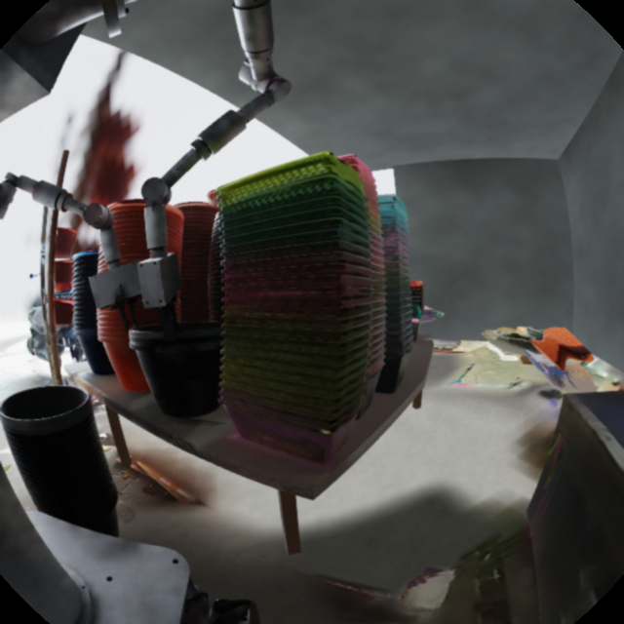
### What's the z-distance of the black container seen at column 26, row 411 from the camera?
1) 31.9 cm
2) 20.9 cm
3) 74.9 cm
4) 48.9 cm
4) 48.9 cm

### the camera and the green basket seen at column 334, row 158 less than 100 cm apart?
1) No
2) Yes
2) Yes

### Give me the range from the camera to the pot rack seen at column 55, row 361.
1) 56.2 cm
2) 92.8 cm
2) 92.8 cm

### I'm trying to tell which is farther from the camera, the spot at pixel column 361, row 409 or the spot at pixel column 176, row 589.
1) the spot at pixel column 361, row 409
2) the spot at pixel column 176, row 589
1) the spot at pixel column 361, row 409

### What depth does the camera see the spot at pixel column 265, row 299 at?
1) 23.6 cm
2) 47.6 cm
2) 47.6 cm

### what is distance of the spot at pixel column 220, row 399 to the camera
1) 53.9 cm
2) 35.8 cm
1) 53.9 cm

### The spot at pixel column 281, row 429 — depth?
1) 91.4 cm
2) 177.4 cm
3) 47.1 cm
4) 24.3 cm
3) 47.1 cm

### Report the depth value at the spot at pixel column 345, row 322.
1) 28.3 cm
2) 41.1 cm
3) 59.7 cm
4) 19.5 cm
2) 41.1 cm

